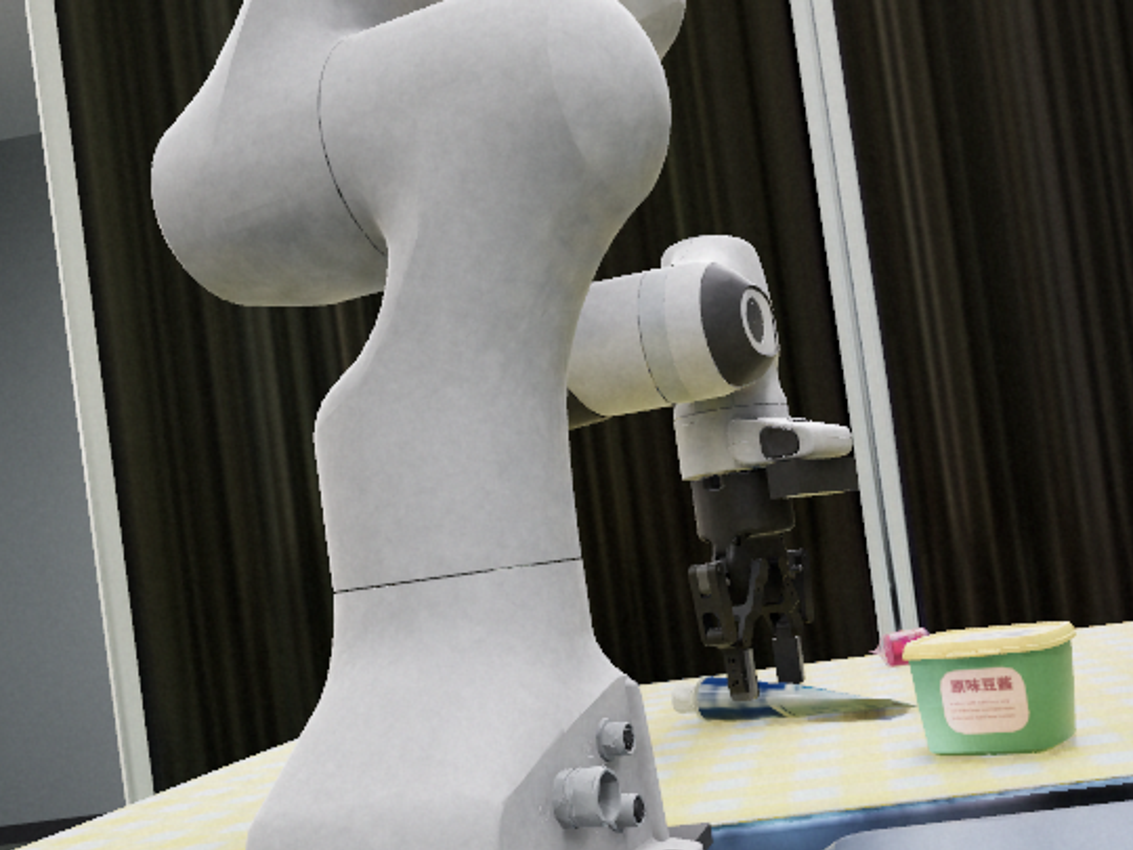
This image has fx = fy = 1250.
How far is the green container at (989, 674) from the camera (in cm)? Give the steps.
Real size ≈ 8.8 cm
Edges: (917, 697), (1074, 685)
Apparent size = √((1074 - 917)² + (697 - 685)²) = 157 px
Distance from the camera = focal length × real size / apparent size = 1250 × 8.8 / 157 = 70.1 cm
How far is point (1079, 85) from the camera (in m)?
1.833
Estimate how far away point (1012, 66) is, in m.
1.830
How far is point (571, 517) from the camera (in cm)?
55.6
